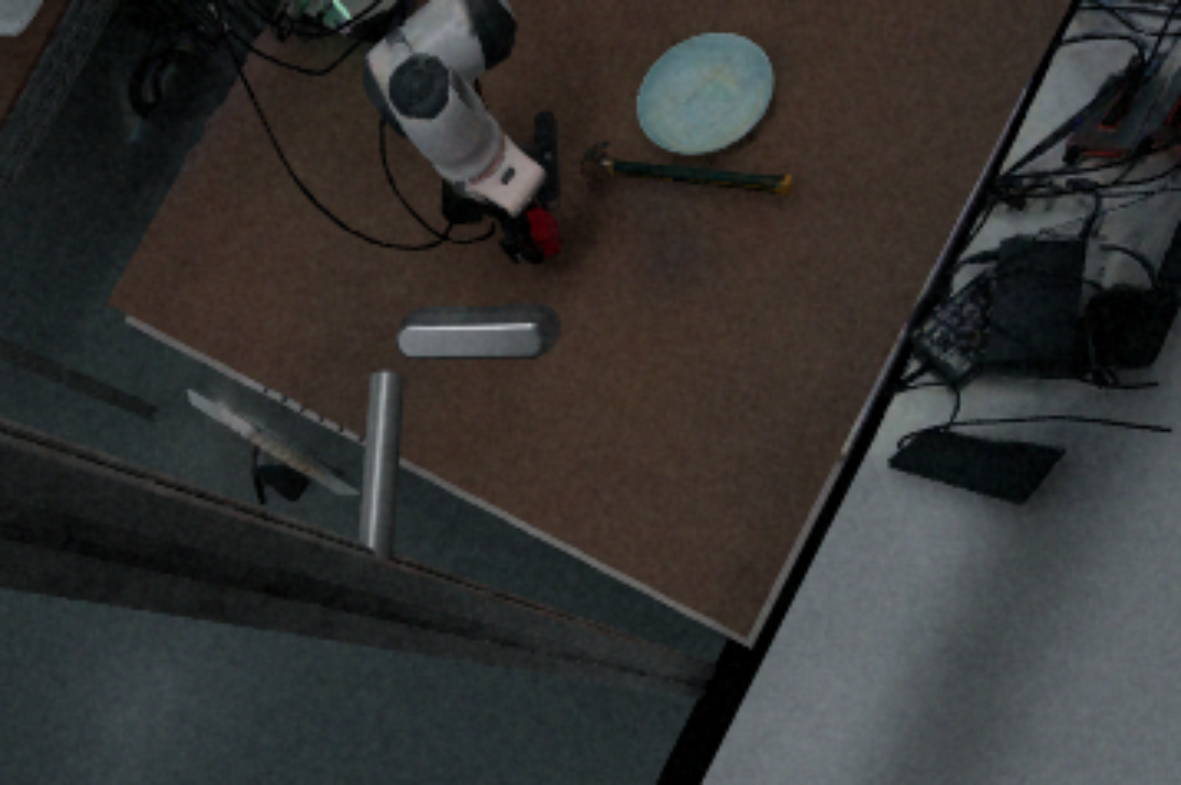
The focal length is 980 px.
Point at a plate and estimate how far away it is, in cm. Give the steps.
Location: (701, 107)
Endpoints: (656, 141), (755, 43)
Size in the image = √((755 − 656)² + (141 − 43)²) = 139 px
Actual size ≈ 18.0 cm
Distance from the camera = focal length × actual size / size in the image = 980 × 18.0 / 139 = 126.9 cm
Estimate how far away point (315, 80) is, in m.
1.636
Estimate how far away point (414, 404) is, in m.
1.397
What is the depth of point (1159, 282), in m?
1.074
